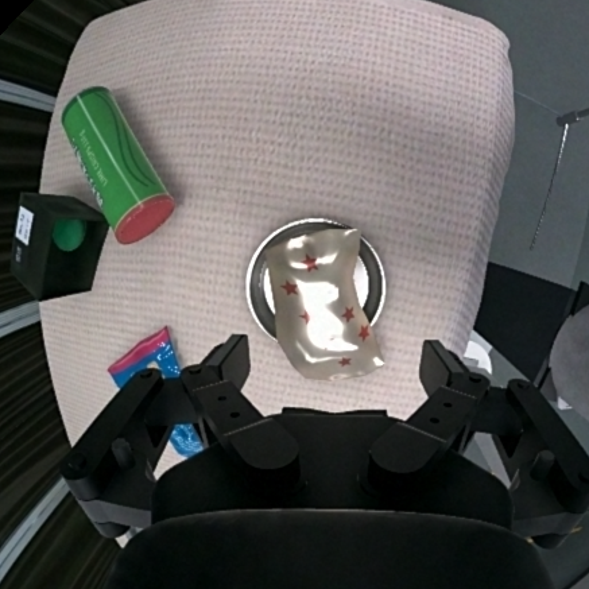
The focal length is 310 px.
In the real world, how wide is the silver snack bag at [325, 348]?
Answer: 8.2 cm
What's the overall length of the silver snack bag at [325, 348]?
Answer: 14.9 cm
